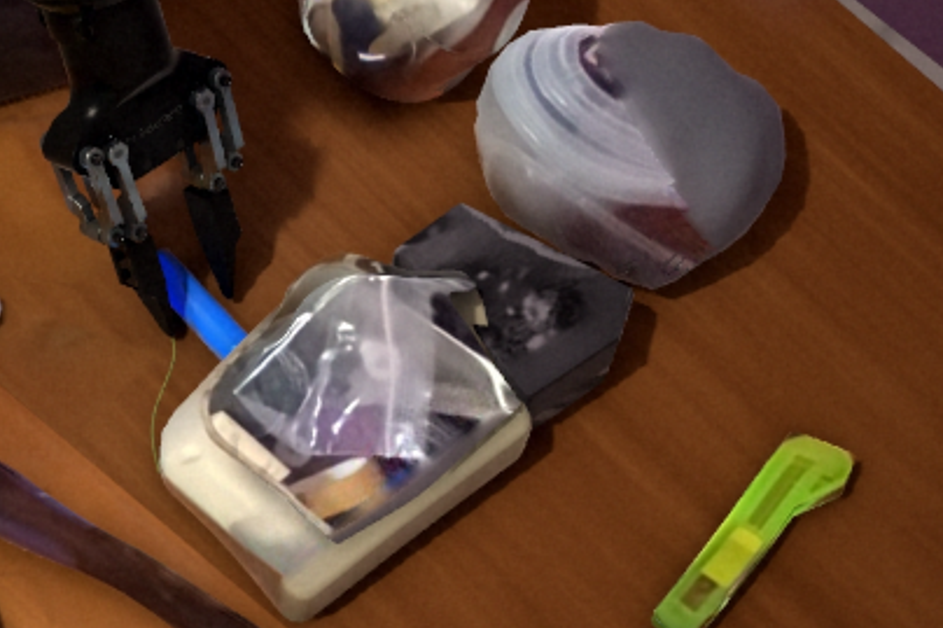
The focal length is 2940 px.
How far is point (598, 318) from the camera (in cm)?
139.4
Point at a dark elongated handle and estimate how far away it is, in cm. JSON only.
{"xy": [3, 491], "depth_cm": 129.2}
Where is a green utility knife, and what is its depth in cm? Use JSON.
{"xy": [780, 479], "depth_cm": 138.7}
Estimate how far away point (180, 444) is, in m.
1.324
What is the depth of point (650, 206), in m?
1.407
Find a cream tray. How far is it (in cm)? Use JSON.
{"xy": [309, 421], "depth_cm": 132.5}
